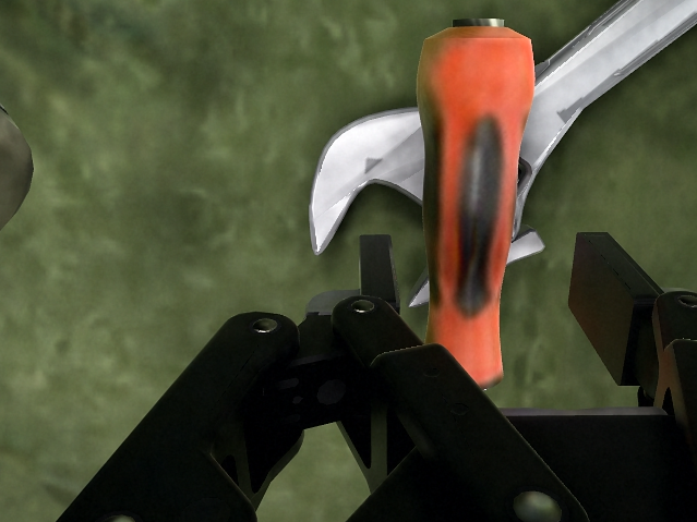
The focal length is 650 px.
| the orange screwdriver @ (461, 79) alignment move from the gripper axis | left 0.6 cm, up 4.7 cm |
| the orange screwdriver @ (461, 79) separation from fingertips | 4.8 cm |
